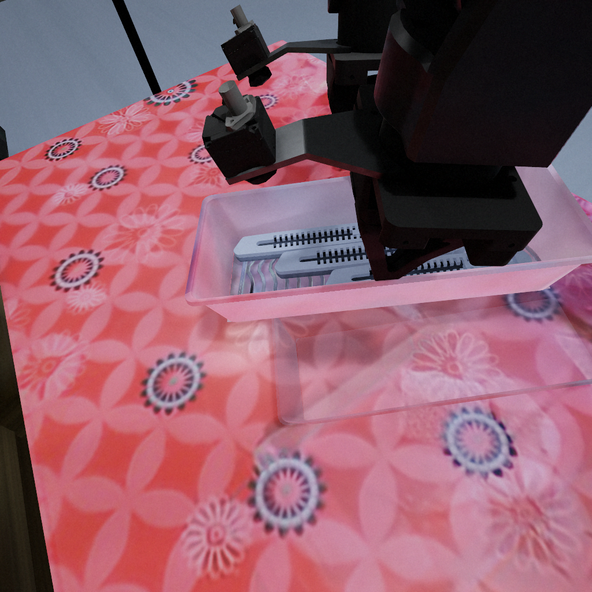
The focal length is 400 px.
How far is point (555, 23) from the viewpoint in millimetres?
111

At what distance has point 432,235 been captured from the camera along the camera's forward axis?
0.161m

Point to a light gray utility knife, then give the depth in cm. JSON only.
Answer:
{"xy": [266, 247], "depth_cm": 34.7}

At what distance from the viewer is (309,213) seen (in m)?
0.356

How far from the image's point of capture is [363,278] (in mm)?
318

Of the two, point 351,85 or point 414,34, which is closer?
point 414,34

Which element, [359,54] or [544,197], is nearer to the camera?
[359,54]

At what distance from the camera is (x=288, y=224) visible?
363mm

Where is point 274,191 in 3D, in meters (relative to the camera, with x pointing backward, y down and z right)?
(-0.344, -0.089, -0.018)

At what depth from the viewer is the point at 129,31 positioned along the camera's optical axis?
49.41 inches

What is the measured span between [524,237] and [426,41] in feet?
0.275

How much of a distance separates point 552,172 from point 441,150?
218 millimetres

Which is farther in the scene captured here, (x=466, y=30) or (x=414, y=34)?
(x=414, y=34)

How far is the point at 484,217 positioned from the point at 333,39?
20.5 centimetres

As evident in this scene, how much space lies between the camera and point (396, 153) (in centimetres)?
17.2

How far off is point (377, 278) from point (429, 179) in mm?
101

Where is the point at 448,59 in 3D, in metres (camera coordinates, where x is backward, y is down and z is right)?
(-0.120, -0.070, 0.045)

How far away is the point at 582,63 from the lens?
120 mm
